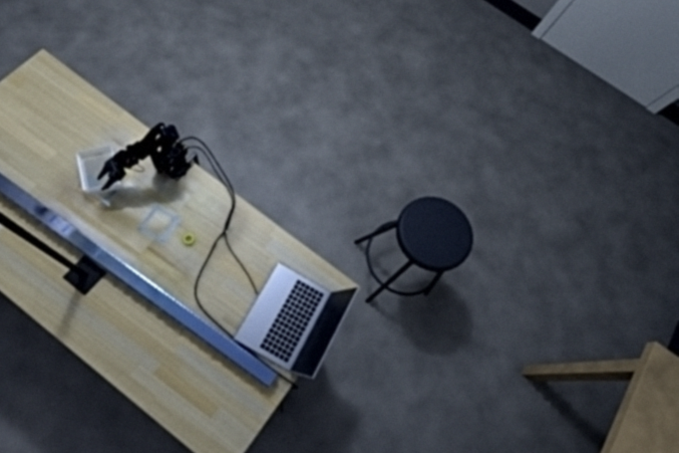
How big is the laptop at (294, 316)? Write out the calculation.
True size ≈ 30.2 cm
Endpoints: (272, 361), (312, 281)
Size in the image = √((312 - 272)² + (361 - 281)²) = 89 px
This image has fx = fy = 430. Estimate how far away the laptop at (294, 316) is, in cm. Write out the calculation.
Distance = focal length × true size / size in the image = 430 × 30.2 / 89 = 145.9 cm
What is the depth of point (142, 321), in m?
1.391
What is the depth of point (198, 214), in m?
1.523
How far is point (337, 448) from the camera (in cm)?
208.3
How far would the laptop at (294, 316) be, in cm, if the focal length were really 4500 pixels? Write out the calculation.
Distance = focal length × true size / size in the image = 4500 × 30.2 / 89 = 1527.0 cm
